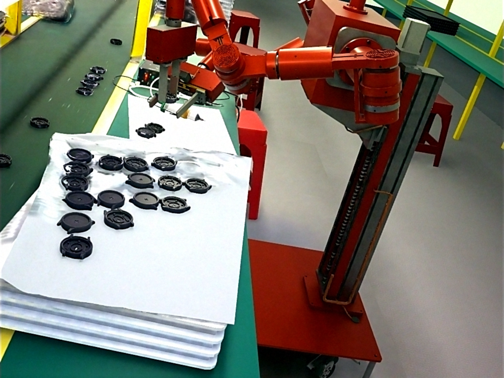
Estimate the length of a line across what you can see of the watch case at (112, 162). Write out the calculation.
Actual size ≈ 4.9 cm
Edge pixels: (99, 160), (123, 165)
Size in the image = √((123 − 99)² + (165 − 160)²) = 25 px
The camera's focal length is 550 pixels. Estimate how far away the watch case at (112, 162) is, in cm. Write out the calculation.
Distance = focal length × actual size / size in the image = 550 × 4.9 / 25 = 107.8 cm
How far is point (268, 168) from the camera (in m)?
3.382
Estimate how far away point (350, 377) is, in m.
1.963
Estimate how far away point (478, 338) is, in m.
2.348
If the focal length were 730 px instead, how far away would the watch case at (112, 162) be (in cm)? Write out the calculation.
Distance = focal length × actual size / size in the image = 730 × 4.9 / 25 = 143.1 cm
